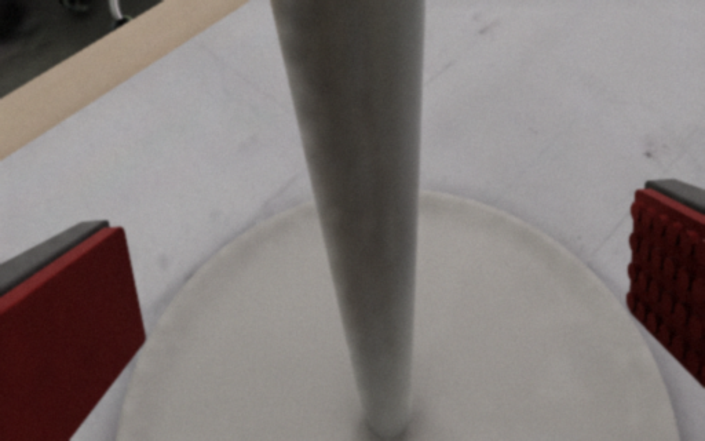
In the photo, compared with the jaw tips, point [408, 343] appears lower.
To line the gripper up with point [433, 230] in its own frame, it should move 3 cm right and 4 cm down.
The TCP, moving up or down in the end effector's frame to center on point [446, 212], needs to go 4 cm down.
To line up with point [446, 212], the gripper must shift right.
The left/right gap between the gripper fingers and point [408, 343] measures 1 cm right.
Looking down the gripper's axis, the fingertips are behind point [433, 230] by 15 cm.
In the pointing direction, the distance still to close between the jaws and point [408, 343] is 3 cm.
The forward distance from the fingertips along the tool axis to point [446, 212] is 16 cm.
